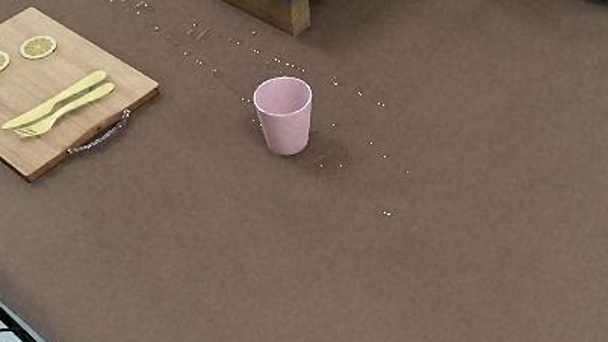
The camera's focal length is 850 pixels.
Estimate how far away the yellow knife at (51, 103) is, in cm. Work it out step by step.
Physical span ≈ 16.4 cm
Edge pixels: (9, 128), (106, 72)
Span in pixels = √((106 - 9)² + (128 - 72)²) = 112 px
Distance from the camera = focal length · physical span / span in pixels = 850 · 16.4 / 112 = 124.5 cm
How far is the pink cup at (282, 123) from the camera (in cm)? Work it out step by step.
Physical span ≈ 10.4 cm
Edge pixels: (282, 77), (282, 154)
Span in pixels = 154 - 77 = 77 px
Distance from the camera = focal length · physical span / span in pixels = 850 · 10.4 / 77 = 114.8 cm
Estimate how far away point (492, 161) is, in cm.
113.5
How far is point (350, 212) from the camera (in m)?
1.089
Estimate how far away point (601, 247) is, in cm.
102.3
